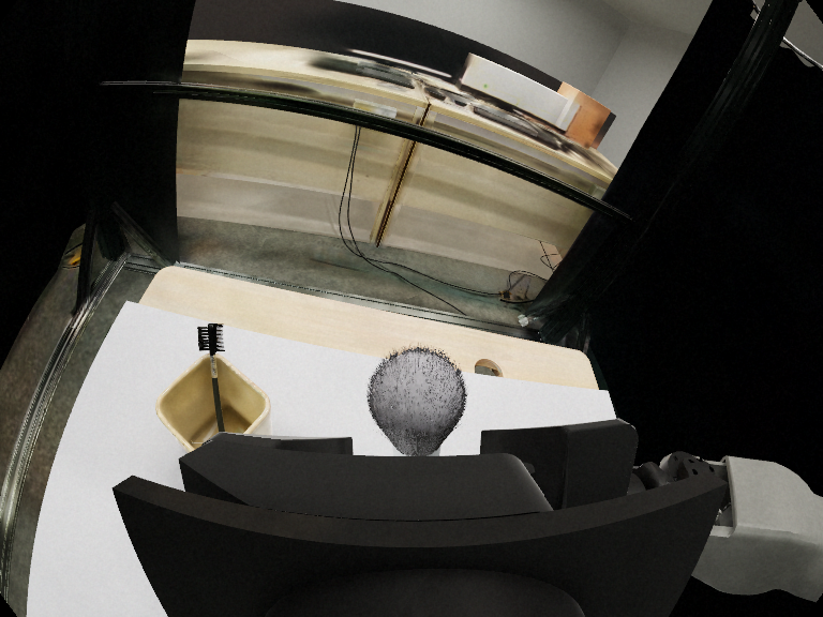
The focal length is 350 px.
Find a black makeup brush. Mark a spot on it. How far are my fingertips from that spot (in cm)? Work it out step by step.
Where the fingertips would meet: pixel (416, 449), depth ≈ 13.8 cm
Black makeup brush: pixel (415, 415), depth ≈ 10.2 cm
Ahead = object depth − fingertip depth = 10.2 − 13.8 = -3.6 cm
Right of the fingertips ≈ -0.1 cm
Down from the fingertips ≈ -2.7 cm
Distance = √(ahead² + right² + down²) = √((-3.6)² + (-0.1)² + (-2.7)²) = 4.5 cm
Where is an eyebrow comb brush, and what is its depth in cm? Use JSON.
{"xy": [211, 334], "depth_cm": 25.7}
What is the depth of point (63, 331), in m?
0.81
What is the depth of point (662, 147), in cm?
101.9
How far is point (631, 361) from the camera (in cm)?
145.5
